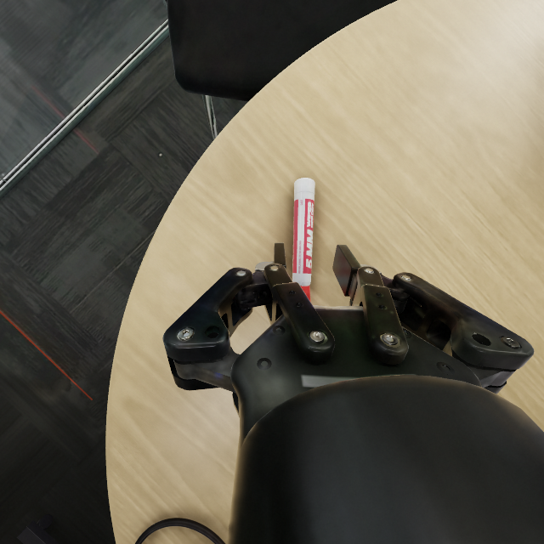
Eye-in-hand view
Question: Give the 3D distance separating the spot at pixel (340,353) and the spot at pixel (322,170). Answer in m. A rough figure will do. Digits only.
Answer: 0.18

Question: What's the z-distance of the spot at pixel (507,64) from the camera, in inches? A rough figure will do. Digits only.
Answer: 8

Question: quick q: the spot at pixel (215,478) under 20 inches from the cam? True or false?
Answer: true

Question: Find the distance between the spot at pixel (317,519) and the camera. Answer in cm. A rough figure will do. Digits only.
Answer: 3

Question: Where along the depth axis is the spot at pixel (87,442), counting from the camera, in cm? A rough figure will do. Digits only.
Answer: 94

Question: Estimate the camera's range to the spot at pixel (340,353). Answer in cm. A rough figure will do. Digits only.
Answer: 8

